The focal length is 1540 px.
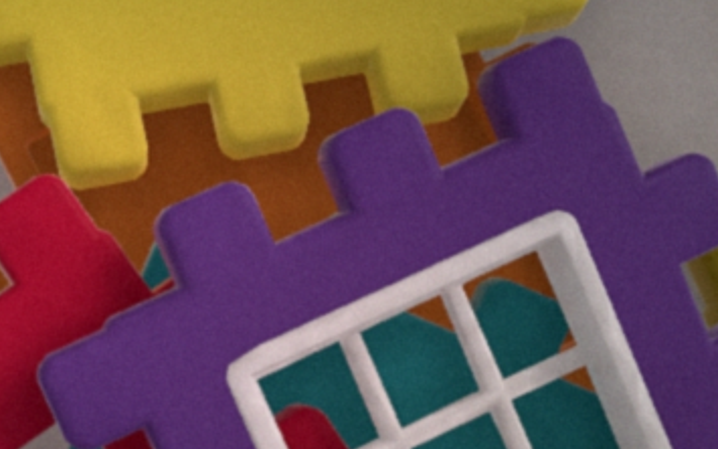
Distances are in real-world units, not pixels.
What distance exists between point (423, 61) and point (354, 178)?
0.022m

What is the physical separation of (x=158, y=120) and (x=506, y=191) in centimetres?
3.7

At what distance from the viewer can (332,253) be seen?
117 mm

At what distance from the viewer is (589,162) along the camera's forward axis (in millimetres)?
123

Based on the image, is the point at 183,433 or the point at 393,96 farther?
the point at 393,96

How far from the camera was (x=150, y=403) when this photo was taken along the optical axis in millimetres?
113

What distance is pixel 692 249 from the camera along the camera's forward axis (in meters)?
0.125

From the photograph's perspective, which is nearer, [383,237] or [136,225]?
[383,237]

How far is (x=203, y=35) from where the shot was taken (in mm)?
134

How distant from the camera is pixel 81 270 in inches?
4.63

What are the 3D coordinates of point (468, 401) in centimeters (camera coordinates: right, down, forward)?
(0.9, 1.4, 12.2)

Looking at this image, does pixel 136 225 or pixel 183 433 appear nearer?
pixel 183 433

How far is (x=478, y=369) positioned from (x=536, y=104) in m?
0.021

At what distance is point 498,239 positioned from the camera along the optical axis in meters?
0.120

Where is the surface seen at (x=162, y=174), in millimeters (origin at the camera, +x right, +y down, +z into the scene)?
(-18, -5, 141)

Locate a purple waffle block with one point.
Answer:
(563, 154)

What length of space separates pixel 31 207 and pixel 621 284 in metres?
0.046

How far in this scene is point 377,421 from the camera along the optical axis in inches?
4.73
